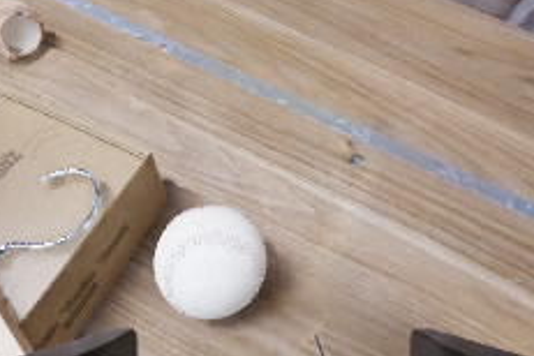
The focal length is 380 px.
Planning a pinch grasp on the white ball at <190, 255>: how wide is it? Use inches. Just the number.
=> 2.6
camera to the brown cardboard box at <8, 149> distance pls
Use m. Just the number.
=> 0.241
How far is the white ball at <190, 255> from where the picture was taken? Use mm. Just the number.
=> 215
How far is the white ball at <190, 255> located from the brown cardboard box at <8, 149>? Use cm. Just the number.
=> 14.1
